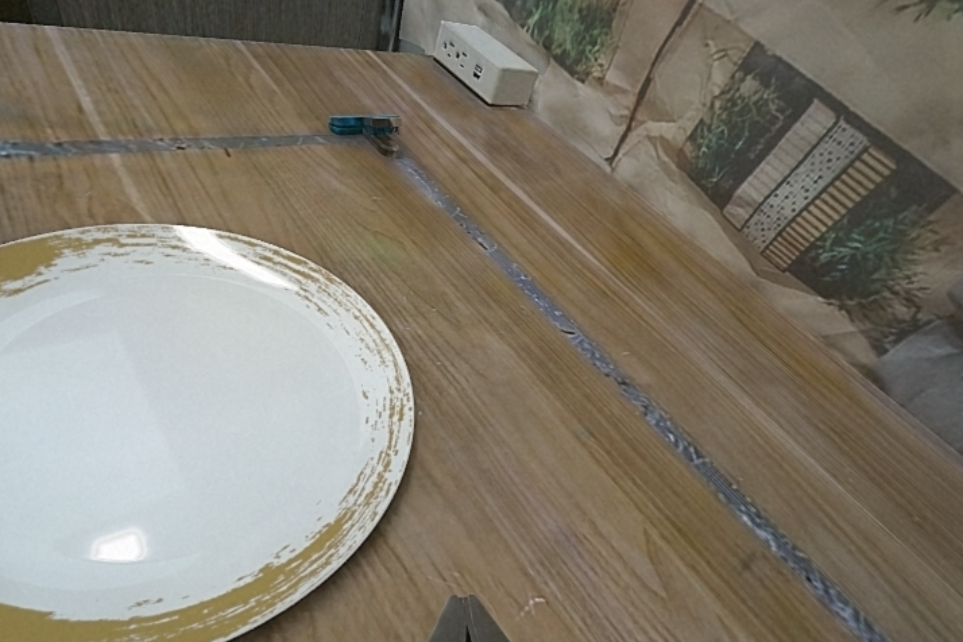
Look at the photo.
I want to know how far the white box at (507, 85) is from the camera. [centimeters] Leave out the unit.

62.8

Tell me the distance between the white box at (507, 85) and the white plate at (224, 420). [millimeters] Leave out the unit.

586

